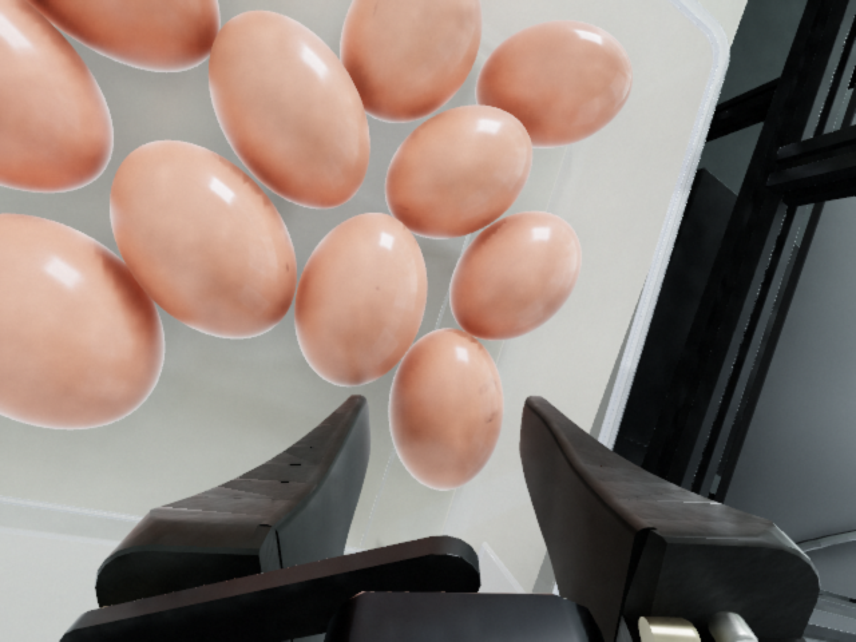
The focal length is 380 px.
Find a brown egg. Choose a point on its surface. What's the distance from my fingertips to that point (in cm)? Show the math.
Where the fingertips would meet: at (444, 422), depth ≈ 12.1 cm
Brown egg: at (432, 400), depth ≈ 11.9 cm
Ahead = object depth − fingertip depth = 11.9 − 12.1 = -0.2 cm
Right of the fingertips ≈ -0.4 cm
Down from the fingertips ≈ -0.8 cm
Straight-line distance = √(ahead² + right² + down²) = √((-0.2)² + (-0.4)² + (-0.8)²) = 0.9 cm
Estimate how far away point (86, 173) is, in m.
0.098
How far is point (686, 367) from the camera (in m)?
0.273
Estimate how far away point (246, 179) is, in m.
0.104
